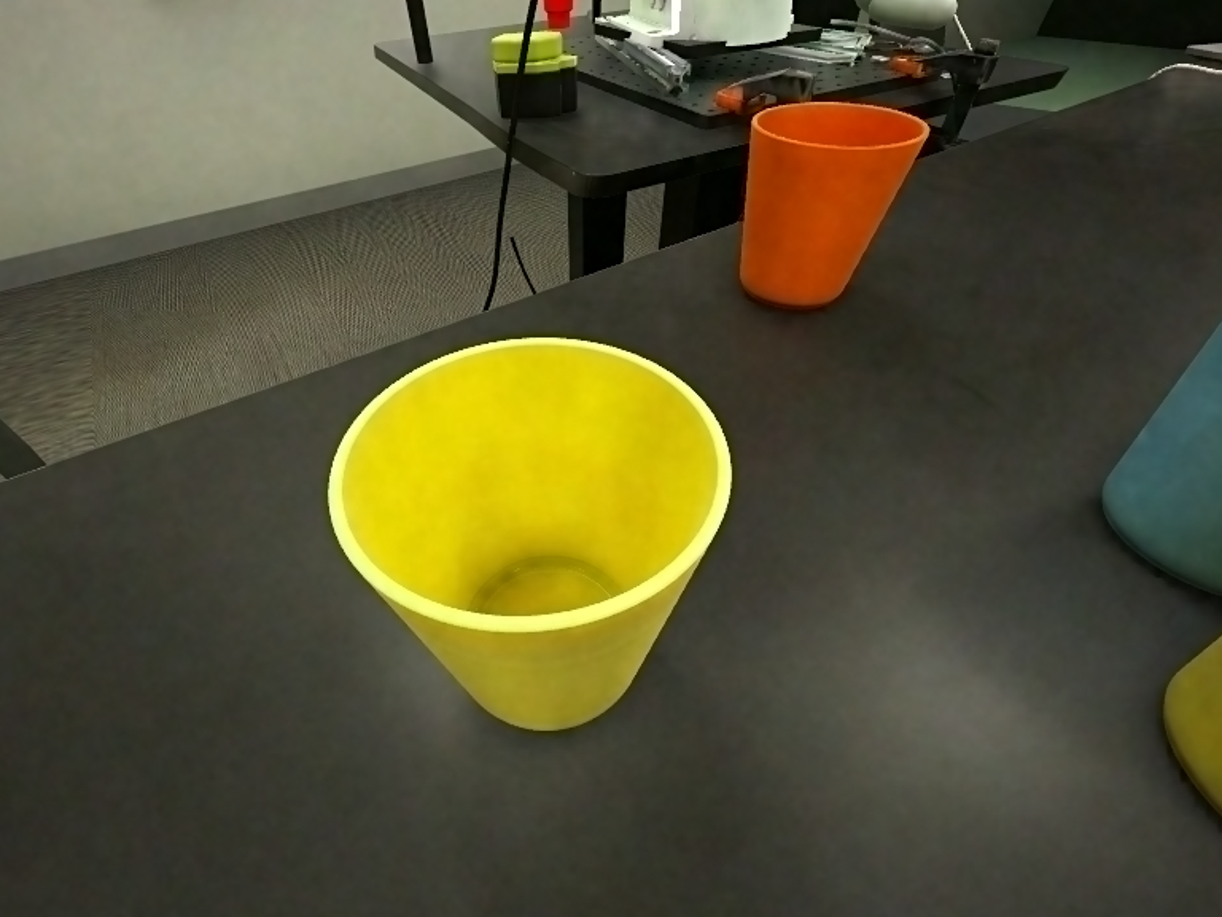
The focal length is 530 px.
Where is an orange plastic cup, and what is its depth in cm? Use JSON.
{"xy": [853, 167], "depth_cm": 22.9}
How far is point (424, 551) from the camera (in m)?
0.14
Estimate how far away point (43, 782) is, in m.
0.14
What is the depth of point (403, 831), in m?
0.13
